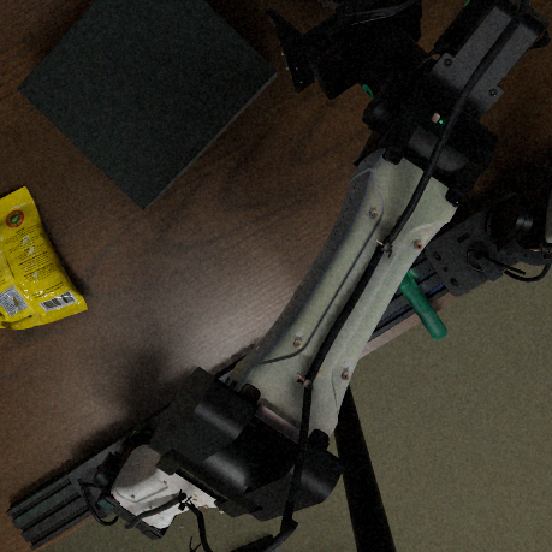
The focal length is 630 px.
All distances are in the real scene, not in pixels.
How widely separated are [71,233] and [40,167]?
8.7 cm

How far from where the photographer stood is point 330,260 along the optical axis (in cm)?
39.3

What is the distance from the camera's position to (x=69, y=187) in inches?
28.73

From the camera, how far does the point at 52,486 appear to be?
80.4 centimetres

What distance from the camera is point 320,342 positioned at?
381mm

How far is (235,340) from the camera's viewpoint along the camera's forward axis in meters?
0.776

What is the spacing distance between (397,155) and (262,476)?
0.224m

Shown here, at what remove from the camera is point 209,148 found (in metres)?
0.718

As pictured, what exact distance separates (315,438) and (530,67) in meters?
0.525

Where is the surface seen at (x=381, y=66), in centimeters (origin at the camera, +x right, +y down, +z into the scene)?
(8.5, -17.0, 49.3)

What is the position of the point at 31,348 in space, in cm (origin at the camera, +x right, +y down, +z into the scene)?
(-30.3, 8.5, 78.0)

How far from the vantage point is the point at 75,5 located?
67.6cm

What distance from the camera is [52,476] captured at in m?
0.823
